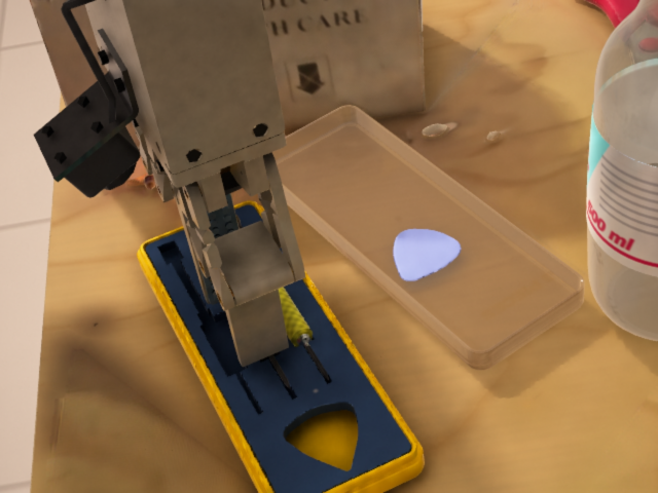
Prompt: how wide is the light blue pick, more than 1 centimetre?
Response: Yep.

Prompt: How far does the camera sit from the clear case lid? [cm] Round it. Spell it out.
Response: Fifty-eight centimetres.

